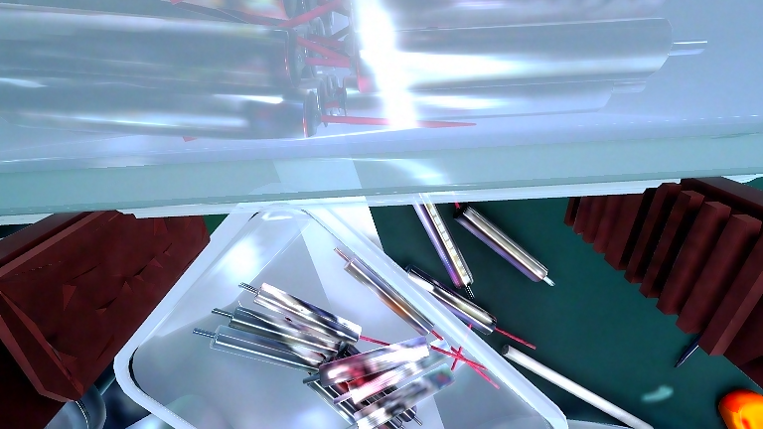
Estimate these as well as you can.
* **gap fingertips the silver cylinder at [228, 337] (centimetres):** 13.0
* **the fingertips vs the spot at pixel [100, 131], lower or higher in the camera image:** lower
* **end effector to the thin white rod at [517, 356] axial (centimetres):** 5.6
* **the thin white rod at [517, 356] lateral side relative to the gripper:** right
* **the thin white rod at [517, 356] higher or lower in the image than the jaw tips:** lower
